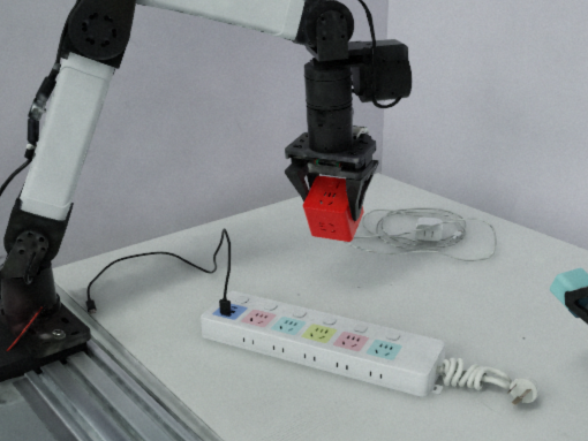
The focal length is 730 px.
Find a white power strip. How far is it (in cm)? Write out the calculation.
Position in the image: (265, 322)
Endpoints: (204, 312), (537, 395)
Size in pixels = √((537 - 204)² + (395 - 312)²) = 343 px
Actual size ≈ 41.2 cm
Depth = focal length · actual size / size in pixels = 730 · 41.2 / 343 = 87.7 cm
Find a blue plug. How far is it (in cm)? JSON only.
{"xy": [583, 278], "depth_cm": 77.8}
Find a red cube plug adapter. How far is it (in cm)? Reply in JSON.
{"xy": [338, 219], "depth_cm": 93.4}
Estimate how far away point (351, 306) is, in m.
1.006
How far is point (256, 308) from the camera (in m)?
0.940
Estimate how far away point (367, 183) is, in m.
0.947
